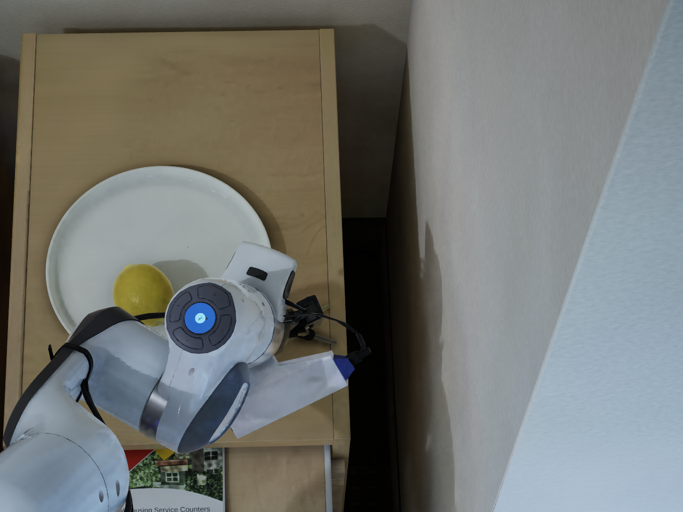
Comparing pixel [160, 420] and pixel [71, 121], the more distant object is pixel [71, 121].
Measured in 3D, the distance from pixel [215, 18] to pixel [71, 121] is 0.25 m.
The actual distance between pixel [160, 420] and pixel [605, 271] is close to 0.74 m.
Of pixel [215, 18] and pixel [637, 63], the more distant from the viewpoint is pixel [215, 18].
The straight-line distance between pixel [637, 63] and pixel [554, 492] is 0.67 m.
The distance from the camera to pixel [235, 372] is 1.81 m.
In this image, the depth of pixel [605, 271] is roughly 1.17 m.
